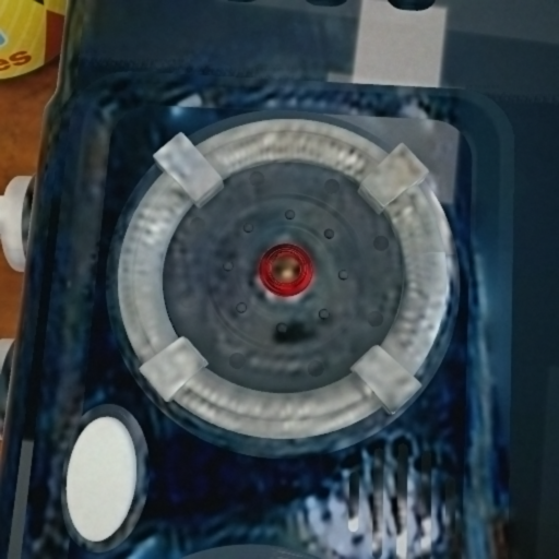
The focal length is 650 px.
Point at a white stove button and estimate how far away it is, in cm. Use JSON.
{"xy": [113, 471], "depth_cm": 15.6}
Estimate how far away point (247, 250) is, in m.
0.165
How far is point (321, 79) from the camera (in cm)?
17.5
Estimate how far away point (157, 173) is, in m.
0.171
